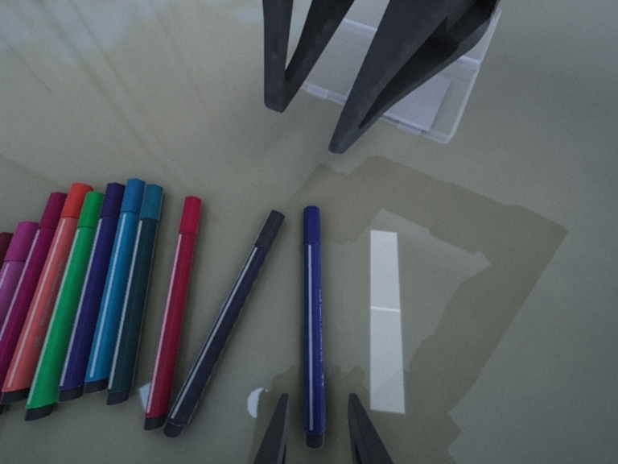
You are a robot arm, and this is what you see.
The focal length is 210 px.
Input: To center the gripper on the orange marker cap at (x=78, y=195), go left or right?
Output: Left
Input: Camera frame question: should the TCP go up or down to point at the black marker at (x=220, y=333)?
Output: Up
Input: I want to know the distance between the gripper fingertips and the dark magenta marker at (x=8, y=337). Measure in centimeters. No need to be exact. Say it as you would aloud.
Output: Seventeen centimetres
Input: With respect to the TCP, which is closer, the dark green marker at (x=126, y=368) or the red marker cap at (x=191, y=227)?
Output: The dark green marker
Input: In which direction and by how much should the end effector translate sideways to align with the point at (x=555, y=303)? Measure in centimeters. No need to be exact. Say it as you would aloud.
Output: Fifteen centimetres to the right
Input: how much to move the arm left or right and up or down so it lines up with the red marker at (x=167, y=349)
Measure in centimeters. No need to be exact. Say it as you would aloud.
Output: Eight centimetres to the left and one centimetre up
